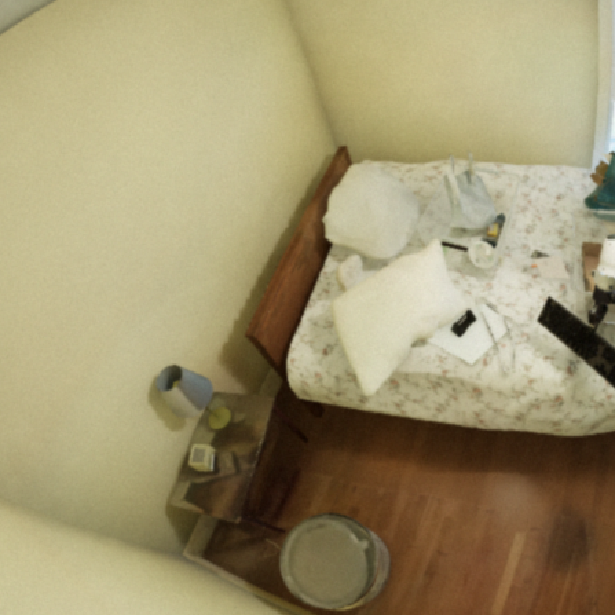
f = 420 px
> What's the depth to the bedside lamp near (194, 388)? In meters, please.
1.76 m.
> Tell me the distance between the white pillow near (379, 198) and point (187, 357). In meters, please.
1.27 m.
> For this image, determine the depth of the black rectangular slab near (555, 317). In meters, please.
1.40 m.
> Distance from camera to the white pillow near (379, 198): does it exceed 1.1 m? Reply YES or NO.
YES.
